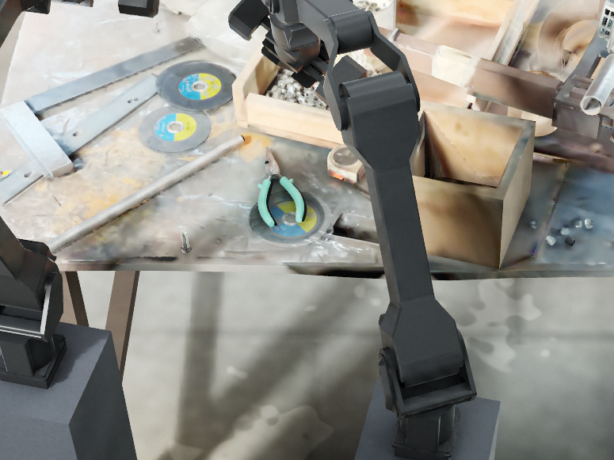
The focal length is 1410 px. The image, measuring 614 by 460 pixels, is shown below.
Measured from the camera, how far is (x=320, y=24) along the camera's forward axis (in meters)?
1.458

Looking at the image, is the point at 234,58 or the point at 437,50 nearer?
the point at 437,50

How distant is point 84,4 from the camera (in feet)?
5.114

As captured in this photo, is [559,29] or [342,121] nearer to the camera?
[342,121]

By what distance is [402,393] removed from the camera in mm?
1464

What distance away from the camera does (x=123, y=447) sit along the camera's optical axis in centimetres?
176.8

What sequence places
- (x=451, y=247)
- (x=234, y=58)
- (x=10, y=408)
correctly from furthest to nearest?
(x=234, y=58)
(x=451, y=247)
(x=10, y=408)

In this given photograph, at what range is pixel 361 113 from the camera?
136.9 centimetres

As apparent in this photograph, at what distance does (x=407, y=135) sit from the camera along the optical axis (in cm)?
138.9

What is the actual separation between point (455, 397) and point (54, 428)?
0.458 m

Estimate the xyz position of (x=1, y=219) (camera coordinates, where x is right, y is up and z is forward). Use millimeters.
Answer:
(-309, 10, 1415)

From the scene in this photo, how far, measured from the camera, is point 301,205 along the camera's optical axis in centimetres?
176.2

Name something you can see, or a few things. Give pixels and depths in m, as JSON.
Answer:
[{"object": "grey steel flat bar", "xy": [126, 104], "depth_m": 1.930}, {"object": "cutting disc", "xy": [181, 140], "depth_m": 1.877}, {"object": "green handled pliers", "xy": [262, 204], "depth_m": 1.766}, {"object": "steel try square", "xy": [122, 73], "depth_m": 1.975}]

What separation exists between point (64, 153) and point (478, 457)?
0.695 m

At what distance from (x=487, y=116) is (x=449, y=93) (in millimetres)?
222

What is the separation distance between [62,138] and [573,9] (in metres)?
0.698

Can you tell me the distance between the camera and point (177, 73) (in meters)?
1.975

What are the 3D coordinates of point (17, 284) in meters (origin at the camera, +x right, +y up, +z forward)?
(-0.307, -0.058, 1.487)
